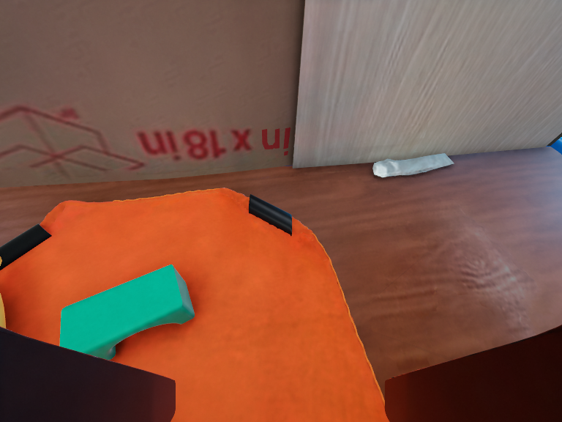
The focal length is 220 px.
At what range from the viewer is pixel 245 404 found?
0.131 metres

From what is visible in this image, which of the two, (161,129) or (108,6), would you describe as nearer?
(108,6)

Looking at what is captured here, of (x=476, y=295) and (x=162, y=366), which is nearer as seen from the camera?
(x=162, y=366)

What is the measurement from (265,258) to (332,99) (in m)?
0.163

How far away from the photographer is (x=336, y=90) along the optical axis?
209 mm

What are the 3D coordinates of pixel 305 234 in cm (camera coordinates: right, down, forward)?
(2.3, 2.1, 20.6)

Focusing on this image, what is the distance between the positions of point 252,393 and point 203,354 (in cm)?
3.9

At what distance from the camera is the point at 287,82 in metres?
0.201

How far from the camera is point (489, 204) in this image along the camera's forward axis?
24.7 cm

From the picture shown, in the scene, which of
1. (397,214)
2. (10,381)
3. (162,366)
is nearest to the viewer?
(10,381)

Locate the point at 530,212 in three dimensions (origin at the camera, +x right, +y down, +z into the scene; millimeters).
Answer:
(274, 2, 243)

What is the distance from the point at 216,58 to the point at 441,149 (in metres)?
0.286

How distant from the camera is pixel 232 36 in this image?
0.171 m

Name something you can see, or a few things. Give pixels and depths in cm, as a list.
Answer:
- white strip [404, 165]: 27.1 cm

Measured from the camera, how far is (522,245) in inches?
8.46

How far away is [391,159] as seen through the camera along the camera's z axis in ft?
0.928

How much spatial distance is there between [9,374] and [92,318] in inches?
4.68

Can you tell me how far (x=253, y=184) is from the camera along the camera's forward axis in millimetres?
246
